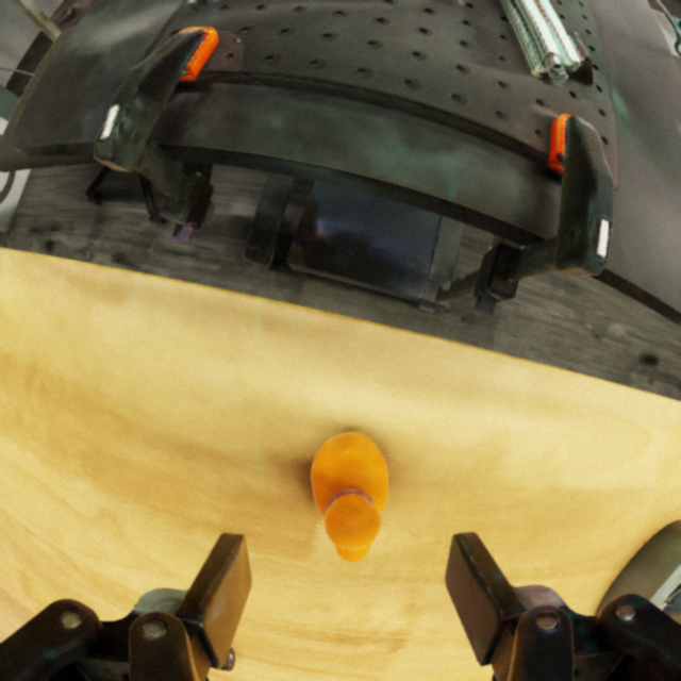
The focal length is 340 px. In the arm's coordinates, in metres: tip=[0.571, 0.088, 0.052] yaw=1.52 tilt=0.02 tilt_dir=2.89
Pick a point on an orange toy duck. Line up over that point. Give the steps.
Orange toy duck: pixel (343, 479)
Where the gripper would land: (347, 515)
Error right in the picture ≈ -0.001 m
Error up in the picture ≈ 0.004 m
Picture right, in the arm's axes = (cos(yaw), sin(yaw)) = (cos(1.52), sin(1.52)) = (0.051, 0.999)
Picture up, in the arm's axes = (-sin(yaw), cos(yaw)) = (-0.999, 0.051)
Move = error right × picture right + error up × picture up = -0.001 × (0.051, 0.999) + 0.004 × (-0.999, 0.051) = (-0.004, -0.001) m
New position = tip + move = (0.571, 0.088) + (-0.004, -0.001) = (0.567, 0.087) m
Length of the move = √((-0.004)² + (-0.001)²) = 0.004 m
Already lined up (within 0.02 m)? 0.004 < 0.02, so yes
